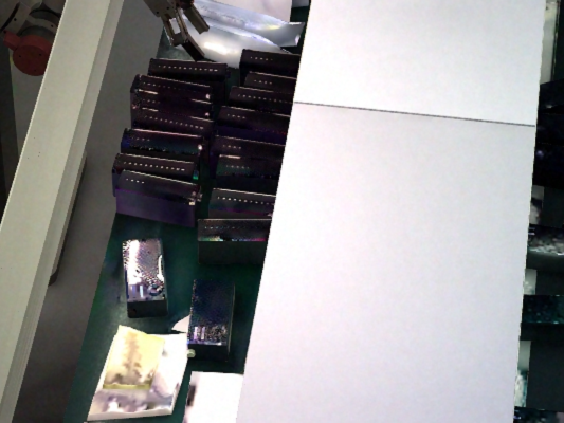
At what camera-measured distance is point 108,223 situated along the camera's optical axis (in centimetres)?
539.1

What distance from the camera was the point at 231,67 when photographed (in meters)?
4.621

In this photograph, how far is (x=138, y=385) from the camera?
4031mm

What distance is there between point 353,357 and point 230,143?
3.385 feet

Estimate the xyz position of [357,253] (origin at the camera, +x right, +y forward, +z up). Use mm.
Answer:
(113, 3571, -63)

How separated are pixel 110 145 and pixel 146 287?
4.729ft

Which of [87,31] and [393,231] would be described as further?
[393,231]

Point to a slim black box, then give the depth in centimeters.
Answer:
[188,126], 441.3 centimeters

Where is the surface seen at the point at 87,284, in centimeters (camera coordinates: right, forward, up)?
(-43.2, 525.9, -16.3)

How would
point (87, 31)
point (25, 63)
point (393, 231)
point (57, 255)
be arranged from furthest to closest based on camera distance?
point (57, 255) > point (25, 63) > point (393, 231) > point (87, 31)

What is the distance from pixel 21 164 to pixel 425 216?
0.949m

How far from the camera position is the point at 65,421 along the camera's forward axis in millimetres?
4014

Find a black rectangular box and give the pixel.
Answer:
(145, 291)

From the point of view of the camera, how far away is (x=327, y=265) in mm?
3552

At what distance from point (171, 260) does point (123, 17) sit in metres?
1.716

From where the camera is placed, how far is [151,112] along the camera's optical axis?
4437mm

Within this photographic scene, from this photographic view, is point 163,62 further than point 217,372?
Yes

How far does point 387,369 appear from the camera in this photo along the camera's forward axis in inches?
134.43

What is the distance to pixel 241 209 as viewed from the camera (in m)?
4.268
